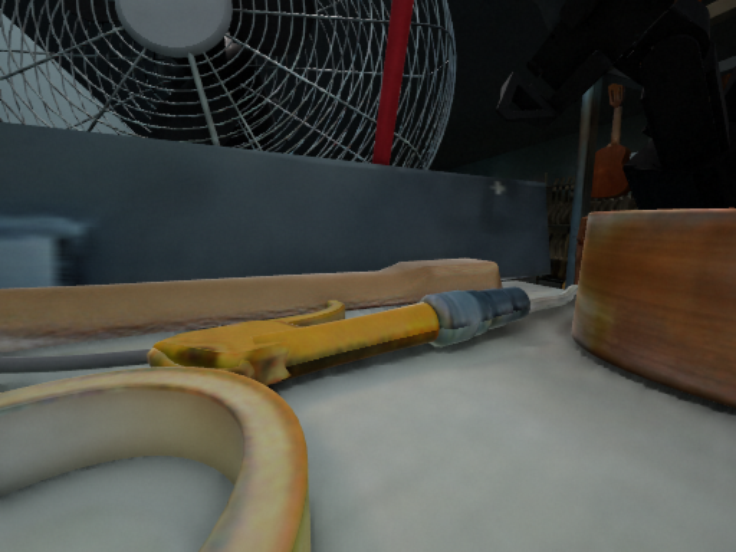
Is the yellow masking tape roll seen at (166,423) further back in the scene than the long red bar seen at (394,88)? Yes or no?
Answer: No
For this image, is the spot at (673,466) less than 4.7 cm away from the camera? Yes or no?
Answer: No
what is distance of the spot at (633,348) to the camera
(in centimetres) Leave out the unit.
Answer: 12.9
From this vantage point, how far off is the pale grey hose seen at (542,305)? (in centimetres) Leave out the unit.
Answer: 22.0
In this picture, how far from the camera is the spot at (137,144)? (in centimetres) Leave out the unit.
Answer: 24.7
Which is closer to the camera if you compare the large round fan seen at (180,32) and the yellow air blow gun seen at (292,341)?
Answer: yellow air blow gun
